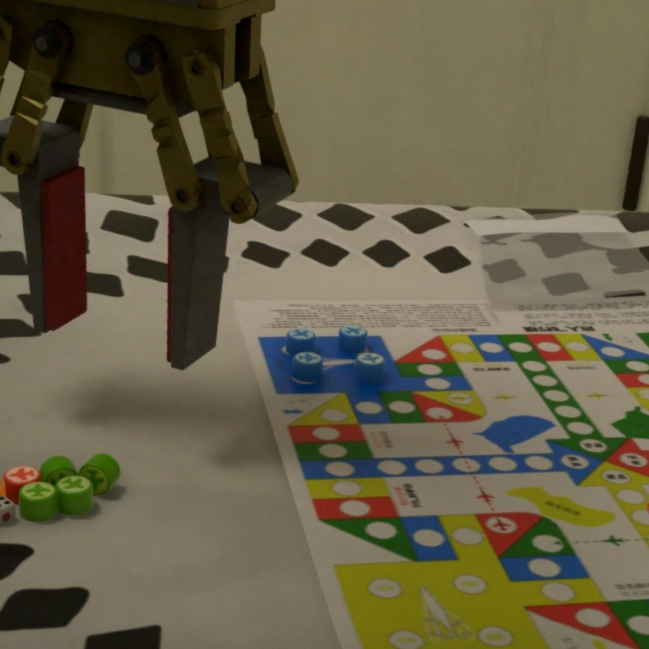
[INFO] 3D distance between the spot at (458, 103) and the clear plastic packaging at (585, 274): 93 centimetres
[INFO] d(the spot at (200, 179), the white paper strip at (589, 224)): 34 centimetres
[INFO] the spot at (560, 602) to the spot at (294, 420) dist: 14 centimetres
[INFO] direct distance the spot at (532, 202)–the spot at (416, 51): 25 centimetres
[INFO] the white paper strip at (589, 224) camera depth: 72 centimetres
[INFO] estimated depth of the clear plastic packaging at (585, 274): 67 centimetres
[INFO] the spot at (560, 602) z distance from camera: 41 centimetres
